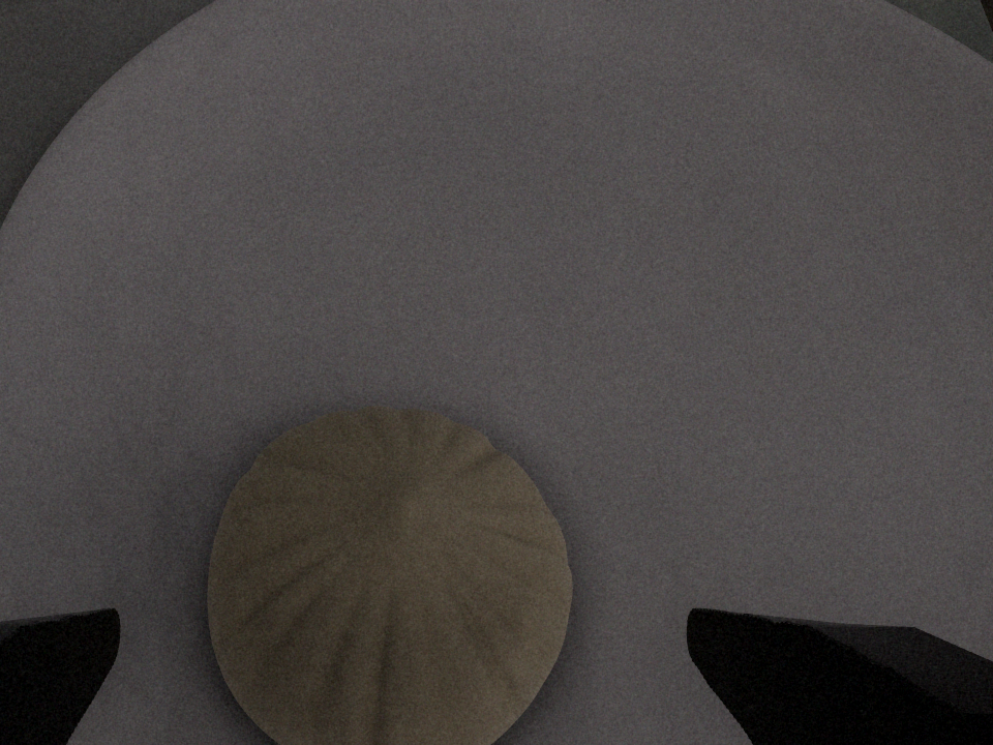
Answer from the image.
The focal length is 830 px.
Q: Approach-axis distance from fingertips to point column 299, row 682, please. (in cm) Just the number.
A: 1.5
Q: Approach-axis distance from fingertips to point column 145, row 644, please. (in cm) Just the number.
A: 4.7
Q: Approach-axis distance from fingertips to point column 738, row 234, please. (in cm) Just the number.
A: 10.7
Q: To center point column 299, row 682 on the gripper's axis, what sideways and vertical motion is required (cm)? Just the number. Use signs: + is left and down.
A: 1.8, 1.6
Q: I'm trying to aim at point column 738, row 234 — tell me the sideways and up/down shift. (in cm) Just the number. Positive means left and down.
A: -10.2, -8.2
Q: Determine whether the gripper is lined up with point column 145, row 644 to a tolerance of 3 centimeters. (yes/no)
A: No
